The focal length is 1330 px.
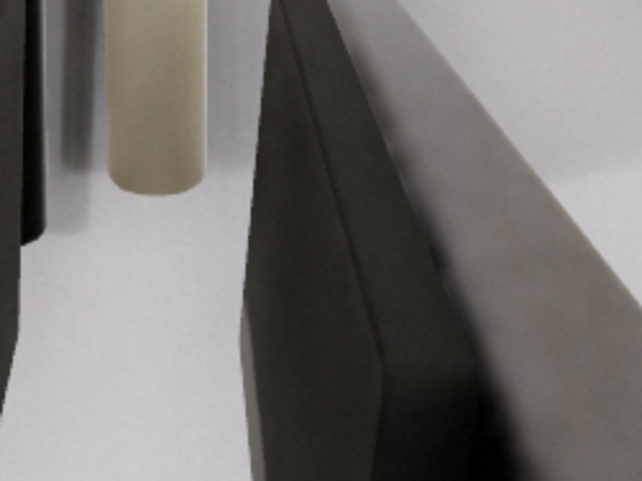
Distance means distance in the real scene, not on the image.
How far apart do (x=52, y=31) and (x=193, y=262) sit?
0.03m

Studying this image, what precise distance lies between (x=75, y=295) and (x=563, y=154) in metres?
0.05

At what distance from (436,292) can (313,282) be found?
1.3 cm

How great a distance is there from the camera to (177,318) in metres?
0.12

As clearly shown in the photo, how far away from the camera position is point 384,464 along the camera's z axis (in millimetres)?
43

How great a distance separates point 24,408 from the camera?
0.12m

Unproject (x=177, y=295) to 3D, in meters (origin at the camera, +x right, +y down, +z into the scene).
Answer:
(-0.013, 0.005, 0.122)

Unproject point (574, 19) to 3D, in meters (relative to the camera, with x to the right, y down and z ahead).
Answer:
(0.021, -0.019, 0.114)

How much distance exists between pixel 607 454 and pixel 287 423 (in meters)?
0.03

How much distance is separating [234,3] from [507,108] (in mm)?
26

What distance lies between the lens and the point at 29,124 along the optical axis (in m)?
0.10

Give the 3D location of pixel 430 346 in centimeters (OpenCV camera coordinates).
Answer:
(0.4, 0.3, 4.4)

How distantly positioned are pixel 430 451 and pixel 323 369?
0.042ft

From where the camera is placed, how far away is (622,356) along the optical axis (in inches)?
1.69

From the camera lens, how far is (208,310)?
0.12m

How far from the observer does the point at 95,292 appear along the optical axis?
12.1cm

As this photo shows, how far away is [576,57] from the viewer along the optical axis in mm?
116

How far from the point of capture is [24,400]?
125mm
